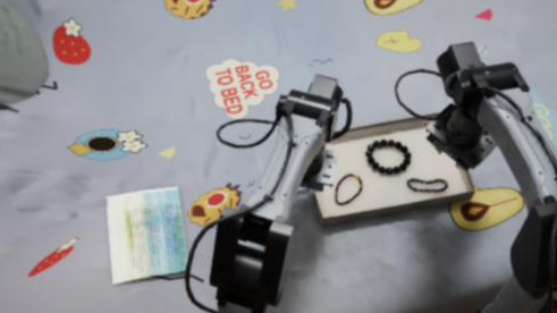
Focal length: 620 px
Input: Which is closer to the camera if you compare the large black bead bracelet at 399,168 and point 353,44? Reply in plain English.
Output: The large black bead bracelet at 399,168 is closest.
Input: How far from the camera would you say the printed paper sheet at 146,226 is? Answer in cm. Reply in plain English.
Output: Depth: 117 centimeters.
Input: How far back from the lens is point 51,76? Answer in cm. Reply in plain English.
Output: 137 centimeters from the camera.
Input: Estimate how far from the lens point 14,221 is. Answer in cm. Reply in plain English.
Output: The camera is 116 centimeters from point 14,221.
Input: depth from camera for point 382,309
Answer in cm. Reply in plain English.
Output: It's 112 centimeters away.
